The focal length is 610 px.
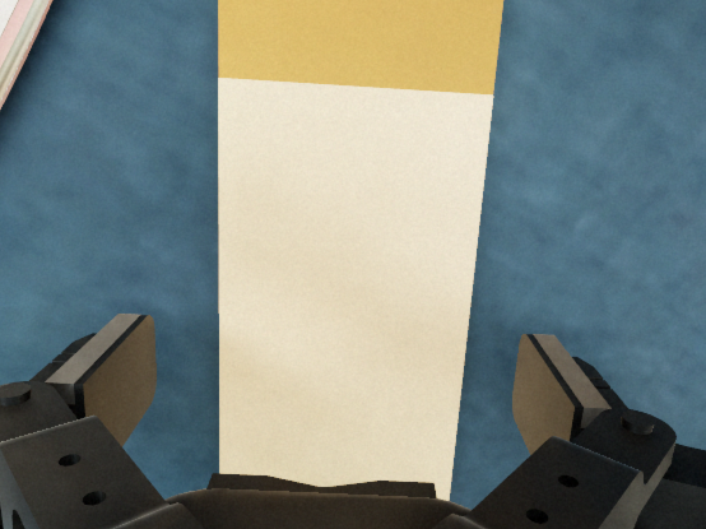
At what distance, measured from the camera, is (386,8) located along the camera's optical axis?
0.488 feet

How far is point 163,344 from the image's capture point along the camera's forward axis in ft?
0.58

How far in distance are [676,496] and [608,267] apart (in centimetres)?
8.3

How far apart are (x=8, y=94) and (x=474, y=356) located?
0.465 feet

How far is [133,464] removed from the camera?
7.6 centimetres

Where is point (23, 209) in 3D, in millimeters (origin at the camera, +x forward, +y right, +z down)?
(166, -88, -15)

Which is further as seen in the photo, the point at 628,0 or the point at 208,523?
the point at 628,0

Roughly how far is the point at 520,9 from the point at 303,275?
87 mm

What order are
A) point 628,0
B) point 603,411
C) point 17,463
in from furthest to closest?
point 628,0
point 603,411
point 17,463

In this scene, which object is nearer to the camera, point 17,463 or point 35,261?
point 17,463

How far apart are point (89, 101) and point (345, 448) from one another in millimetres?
118

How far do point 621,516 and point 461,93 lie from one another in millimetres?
108

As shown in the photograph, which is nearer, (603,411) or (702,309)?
(603,411)

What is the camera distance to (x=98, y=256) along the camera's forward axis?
0.555 feet

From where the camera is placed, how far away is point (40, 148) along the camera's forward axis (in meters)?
0.16

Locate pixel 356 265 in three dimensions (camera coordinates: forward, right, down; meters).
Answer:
(0.166, 0.001, 0.000)

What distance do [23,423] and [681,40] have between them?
0.16 metres

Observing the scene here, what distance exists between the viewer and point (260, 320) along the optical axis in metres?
0.17

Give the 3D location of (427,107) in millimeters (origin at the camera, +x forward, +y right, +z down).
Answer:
(155, 19, -40)

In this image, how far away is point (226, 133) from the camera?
15.8cm

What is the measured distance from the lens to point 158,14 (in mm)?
152

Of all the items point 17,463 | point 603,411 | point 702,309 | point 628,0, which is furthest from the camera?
point 702,309

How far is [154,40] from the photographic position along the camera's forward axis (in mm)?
154
